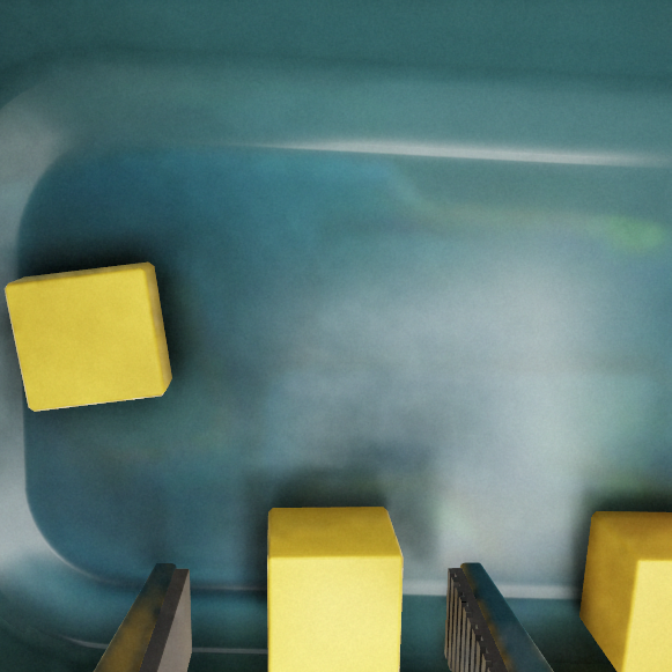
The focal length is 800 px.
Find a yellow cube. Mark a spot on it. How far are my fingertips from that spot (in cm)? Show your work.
Where the fingertips would meet: at (318, 600), depth ≈ 17.9 cm
Yellow cube: at (339, 606), depth ≈ 17.2 cm
Ahead = object depth - fingertip depth = 17.2 - 17.9 = -0.7 cm
Right of the fingertips ≈ 0.4 cm
Down from the fingertips ≈ -0.1 cm
Total distance = √(ahead² + right² + down²) = √((-0.7)² + 0.4² + (-0.1)²) = 0.8 cm
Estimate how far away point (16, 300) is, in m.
0.168
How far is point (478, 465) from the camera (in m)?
0.194
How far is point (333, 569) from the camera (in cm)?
17.0
